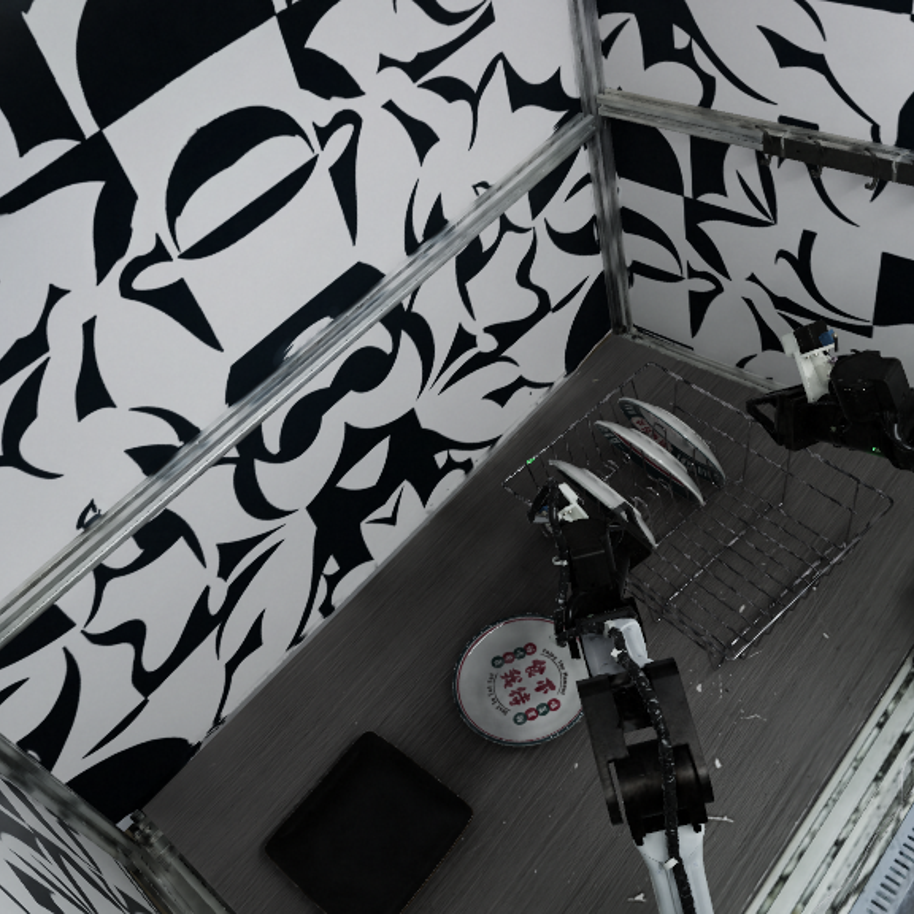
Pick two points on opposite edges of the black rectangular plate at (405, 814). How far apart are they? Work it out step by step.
Physical span ≈ 20.5 cm
Edges: (315, 902), (422, 768)
Span in pixels = √((422 - 315)² + (902 - 768)²) = 171 px
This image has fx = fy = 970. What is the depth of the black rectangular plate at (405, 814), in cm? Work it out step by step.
Depth = focal length · physical span / span in pixels = 970 · 20.5 / 171 = 116.3 cm
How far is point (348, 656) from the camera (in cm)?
143.3
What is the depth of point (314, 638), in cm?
146.6
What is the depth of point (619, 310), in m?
1.789
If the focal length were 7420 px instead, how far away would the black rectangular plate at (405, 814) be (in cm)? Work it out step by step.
Depth = focal length · physical span / span in pixels = 7420 · 20.5 / 171 = 889.5 cm
